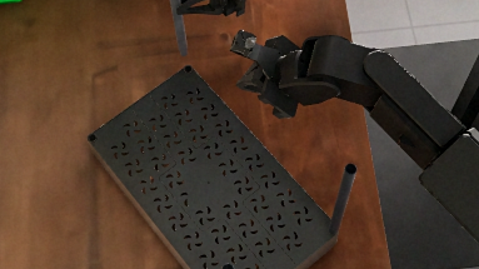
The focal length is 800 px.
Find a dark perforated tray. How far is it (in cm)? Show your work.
Location: (204, 183)
Endpoints: (157, 235), (266, 148)
Span in pixels = √((266 − 157)² + (235 − 148)²) = 139 px
Physical span ≈ 22.7 cm
Depth = focal length × physical span / span in pixels = 800 × 22.7 / 139 = 130.6 cm
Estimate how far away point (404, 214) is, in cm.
192.2
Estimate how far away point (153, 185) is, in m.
1.299
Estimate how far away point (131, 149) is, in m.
1.331
